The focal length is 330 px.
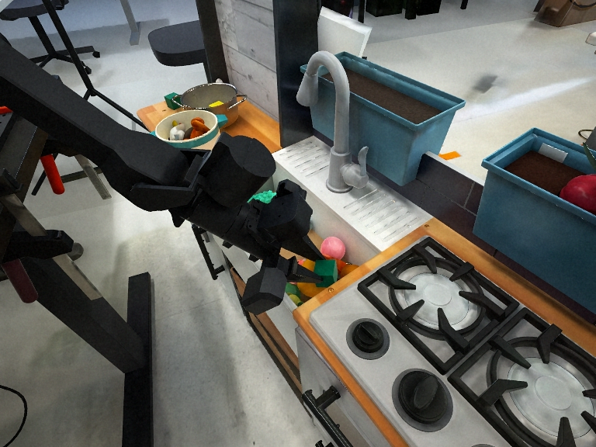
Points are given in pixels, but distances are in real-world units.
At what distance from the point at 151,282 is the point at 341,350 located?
984mm

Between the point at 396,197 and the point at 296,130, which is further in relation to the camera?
the point at 296,130

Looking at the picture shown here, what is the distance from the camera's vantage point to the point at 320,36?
1540 mm

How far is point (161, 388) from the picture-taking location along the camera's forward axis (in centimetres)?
92.9

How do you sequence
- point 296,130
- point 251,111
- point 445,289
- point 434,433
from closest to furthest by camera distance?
point 434,433
point 445,289
point 296,130
point 251,111

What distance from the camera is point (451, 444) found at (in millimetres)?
313

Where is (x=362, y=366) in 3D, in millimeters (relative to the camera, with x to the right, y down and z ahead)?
(71, 157, 367)

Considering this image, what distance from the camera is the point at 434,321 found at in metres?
0.40

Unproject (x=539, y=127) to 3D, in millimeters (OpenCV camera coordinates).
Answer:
(1261, -500, 1741)

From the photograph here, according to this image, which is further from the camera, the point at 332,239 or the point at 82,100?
the point at 332,239

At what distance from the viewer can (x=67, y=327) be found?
1076mm

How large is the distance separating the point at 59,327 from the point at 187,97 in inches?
34.09

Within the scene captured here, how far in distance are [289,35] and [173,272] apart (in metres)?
0.92

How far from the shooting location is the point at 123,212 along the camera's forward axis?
4.765ft

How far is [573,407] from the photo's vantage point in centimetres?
32.6

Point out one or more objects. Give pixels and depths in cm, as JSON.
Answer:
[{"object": "grey faucet", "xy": [351, 178], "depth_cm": 53.8}, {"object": "stove knob", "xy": [413, 392], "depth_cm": 33.4}, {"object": "tap spout", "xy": [310, 74], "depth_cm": 52.2}]

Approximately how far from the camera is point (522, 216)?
36.7 centimetres

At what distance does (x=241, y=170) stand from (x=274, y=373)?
771 mm
